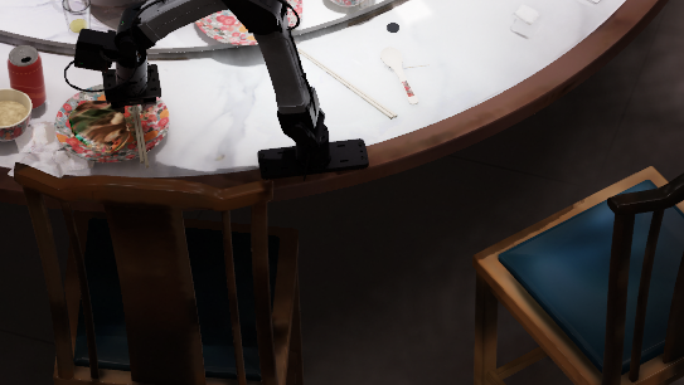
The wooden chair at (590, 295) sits 4.89 m from the camera.
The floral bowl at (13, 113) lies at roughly 4.82 m from the camera.
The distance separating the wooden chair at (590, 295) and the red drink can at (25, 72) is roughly 1.14 m.
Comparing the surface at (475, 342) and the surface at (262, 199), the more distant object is the surface at (475, 342).
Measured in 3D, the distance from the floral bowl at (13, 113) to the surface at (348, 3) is 0.68 m.
